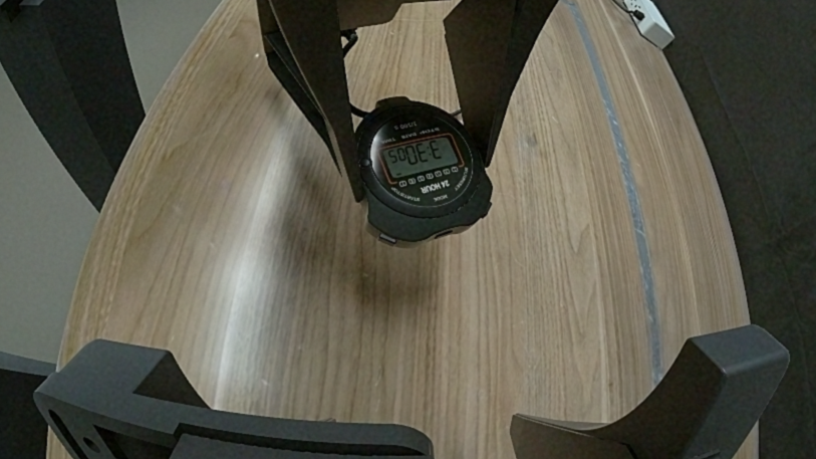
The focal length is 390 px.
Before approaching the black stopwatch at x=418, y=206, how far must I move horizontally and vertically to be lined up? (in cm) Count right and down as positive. -0.1, -8.2
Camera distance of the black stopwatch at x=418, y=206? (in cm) 15.6
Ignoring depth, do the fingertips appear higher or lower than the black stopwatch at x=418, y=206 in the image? lower
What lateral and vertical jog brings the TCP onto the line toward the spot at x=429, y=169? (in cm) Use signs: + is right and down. +0.4, -9.4
